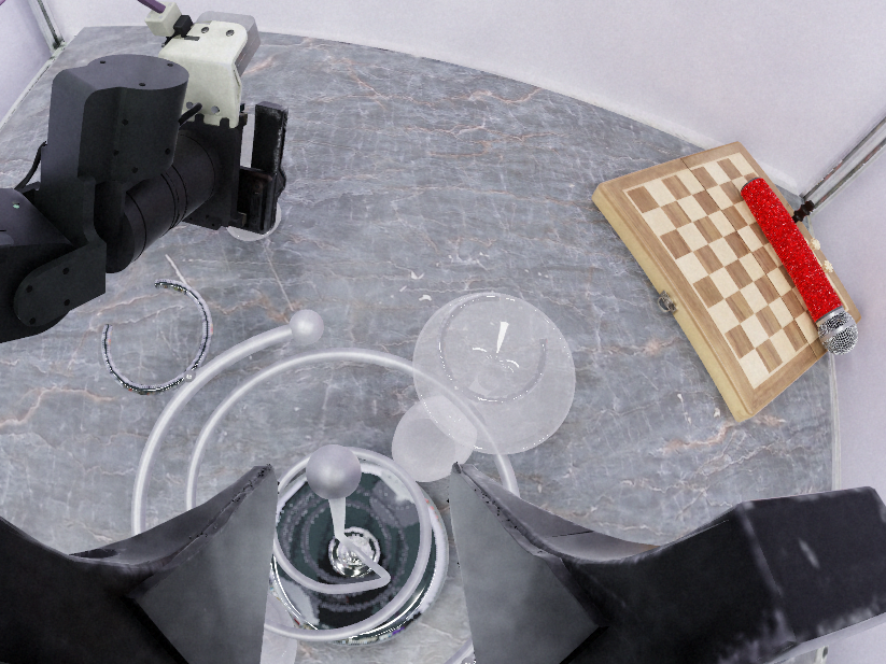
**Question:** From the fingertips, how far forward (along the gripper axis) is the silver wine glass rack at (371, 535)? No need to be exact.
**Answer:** ~11 cm.

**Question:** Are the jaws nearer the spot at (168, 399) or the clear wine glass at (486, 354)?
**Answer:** The clear wine glass at (486, 354).

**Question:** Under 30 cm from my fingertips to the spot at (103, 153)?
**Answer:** Yes.

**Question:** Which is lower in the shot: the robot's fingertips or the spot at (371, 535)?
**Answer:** The spot at (371, 535).

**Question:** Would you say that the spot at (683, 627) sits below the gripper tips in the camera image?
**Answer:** Yes.

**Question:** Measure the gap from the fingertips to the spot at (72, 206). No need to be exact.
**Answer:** ~21 cm.

